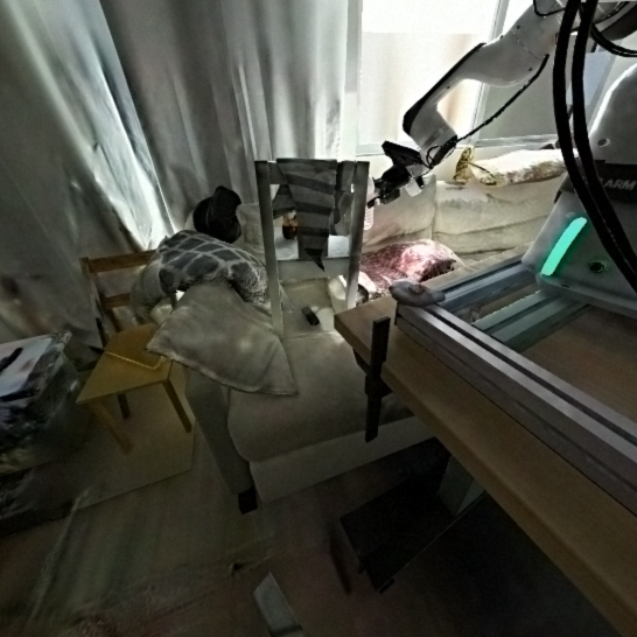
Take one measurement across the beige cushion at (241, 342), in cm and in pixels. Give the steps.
Actual size ≈ 31.8 cm
Opposite edges: (171, 310), (289, 365)
Size in pixels = √((289 - 171)² + (365 - 310)²) = 130 px
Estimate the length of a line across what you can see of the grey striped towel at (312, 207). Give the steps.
Actual size ≈ 22.2 cm
Opposite edges: (309, 255), (317, 158)
Size in pixels = √((317 - 309)² + (255 - 158)²) = 97 px
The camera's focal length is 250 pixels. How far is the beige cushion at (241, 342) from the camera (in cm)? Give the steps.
Depth = focal length × actual size / size in pixels = 250 × 31.8 / 130 = 61.2 cm
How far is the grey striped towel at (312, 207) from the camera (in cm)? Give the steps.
Depth = focal length × actual size / size in pixels = 250 × 22.2 / 97 = 57.2 cm
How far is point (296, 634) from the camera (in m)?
0.568
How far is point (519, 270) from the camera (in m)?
0.379
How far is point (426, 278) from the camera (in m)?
0.897
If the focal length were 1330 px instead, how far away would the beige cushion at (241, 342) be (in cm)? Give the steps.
Depth = focal length × actual size / size in pixels = 1330 × 31.8 / 130 = 325.3 cm
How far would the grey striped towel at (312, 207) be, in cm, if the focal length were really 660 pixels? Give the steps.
Depth = focal length × actual size / size in pixels = 660 × 22.2 / 97 = 151.1 cm
